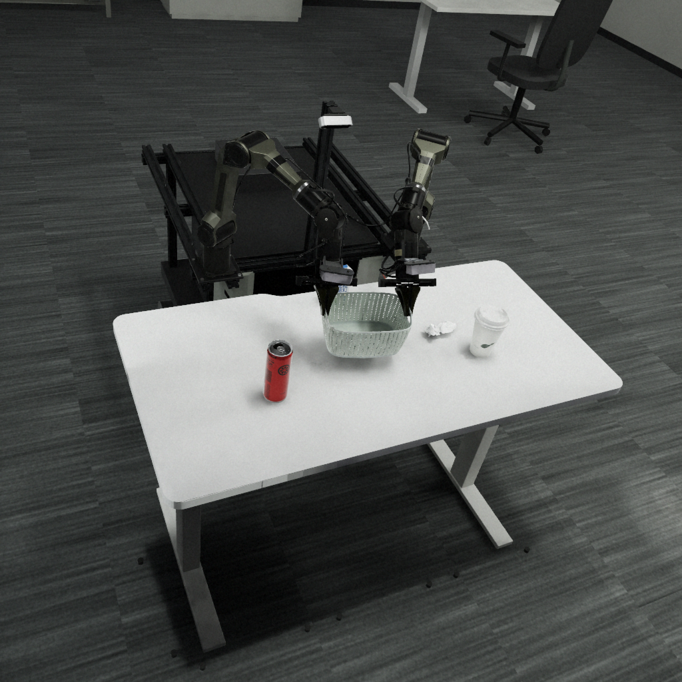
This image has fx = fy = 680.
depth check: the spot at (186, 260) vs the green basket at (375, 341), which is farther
The spot at (186, 260) is deeper.
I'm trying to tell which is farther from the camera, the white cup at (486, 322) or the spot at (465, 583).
That would be the spot at (465, 583).
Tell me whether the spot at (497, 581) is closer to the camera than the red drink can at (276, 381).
Nope.
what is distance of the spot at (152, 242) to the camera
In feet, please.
The spot at (152, 242) sits about 10.8 ft away.
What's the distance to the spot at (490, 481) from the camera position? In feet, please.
8.1 ft from the camera.
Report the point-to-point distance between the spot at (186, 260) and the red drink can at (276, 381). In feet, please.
Approximately 4.7 ft.
